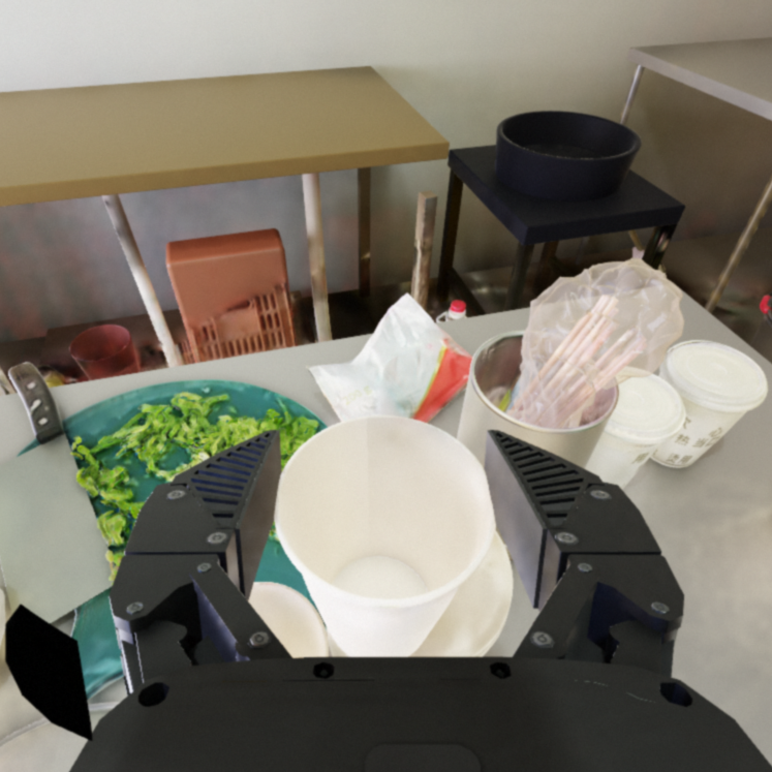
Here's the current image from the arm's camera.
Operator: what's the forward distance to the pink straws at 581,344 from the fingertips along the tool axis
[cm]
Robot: 13.0
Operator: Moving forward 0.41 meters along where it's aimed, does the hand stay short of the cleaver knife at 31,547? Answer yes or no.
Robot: no
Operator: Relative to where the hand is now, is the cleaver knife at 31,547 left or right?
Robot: left
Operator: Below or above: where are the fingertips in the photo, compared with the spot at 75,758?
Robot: above
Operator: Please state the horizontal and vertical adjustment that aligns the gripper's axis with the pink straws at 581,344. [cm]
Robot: right: 12.7, then up: 1.5
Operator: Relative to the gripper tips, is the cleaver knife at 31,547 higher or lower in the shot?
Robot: lower
